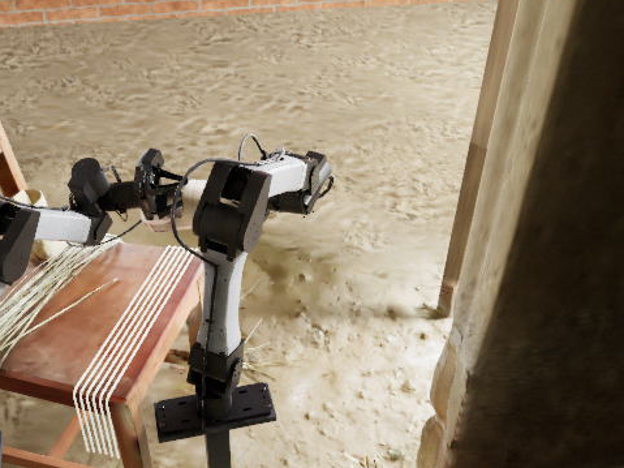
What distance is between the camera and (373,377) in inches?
80.54

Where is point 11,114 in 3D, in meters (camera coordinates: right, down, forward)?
(-1.196, -0.477, 2.974)

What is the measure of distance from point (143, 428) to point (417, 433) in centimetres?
75.1

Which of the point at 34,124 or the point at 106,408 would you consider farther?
the point at 34,124

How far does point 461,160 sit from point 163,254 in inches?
61.59

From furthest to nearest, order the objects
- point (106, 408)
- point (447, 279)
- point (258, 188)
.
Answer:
1. point (447, 279)
2. point (106, 408)
3. point (258, 188)

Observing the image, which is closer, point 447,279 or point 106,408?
point 106,408

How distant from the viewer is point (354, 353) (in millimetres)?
2111

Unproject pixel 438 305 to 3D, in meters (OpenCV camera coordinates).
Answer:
(0.378, 0.214, 2.237)

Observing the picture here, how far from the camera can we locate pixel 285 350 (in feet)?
6.957

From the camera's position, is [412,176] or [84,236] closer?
[84,236]

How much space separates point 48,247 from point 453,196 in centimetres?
154.0

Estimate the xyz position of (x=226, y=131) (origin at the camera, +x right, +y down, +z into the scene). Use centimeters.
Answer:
(-34.1, -40.8, 296.7)

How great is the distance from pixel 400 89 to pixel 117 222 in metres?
1.458

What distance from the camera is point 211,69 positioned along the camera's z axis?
132.11 inches

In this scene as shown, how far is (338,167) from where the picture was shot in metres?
2.814

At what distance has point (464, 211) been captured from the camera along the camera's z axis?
199.9cm

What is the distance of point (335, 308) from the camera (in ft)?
7.380

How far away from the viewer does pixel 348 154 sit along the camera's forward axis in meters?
2.888

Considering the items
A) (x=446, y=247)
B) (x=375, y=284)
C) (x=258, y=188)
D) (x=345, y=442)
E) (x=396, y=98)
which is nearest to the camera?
(x=258, y=188)

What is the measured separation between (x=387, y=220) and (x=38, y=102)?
153.8cm

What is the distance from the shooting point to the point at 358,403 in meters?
1.977

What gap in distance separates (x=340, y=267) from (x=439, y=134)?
0.935m
